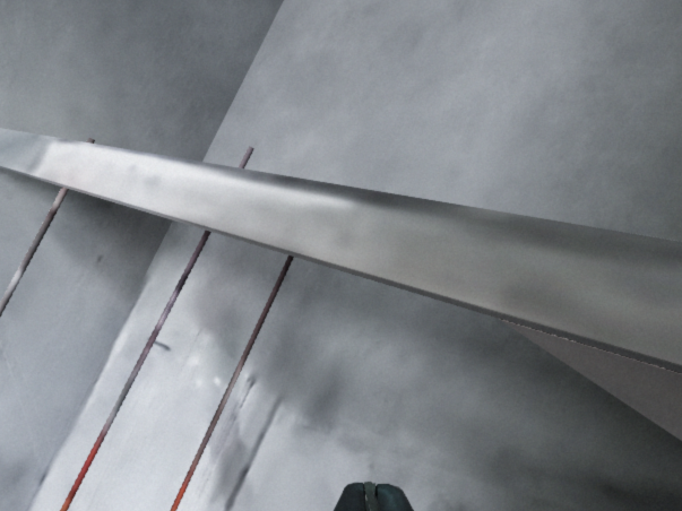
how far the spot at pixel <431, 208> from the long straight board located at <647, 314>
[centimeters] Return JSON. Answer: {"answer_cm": 17.9}
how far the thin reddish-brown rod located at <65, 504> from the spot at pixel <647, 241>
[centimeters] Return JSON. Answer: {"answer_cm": 102.8}
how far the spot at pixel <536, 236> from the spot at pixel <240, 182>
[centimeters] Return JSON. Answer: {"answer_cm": 33.6}
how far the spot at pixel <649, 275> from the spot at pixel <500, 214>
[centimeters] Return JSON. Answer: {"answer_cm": 11.2}
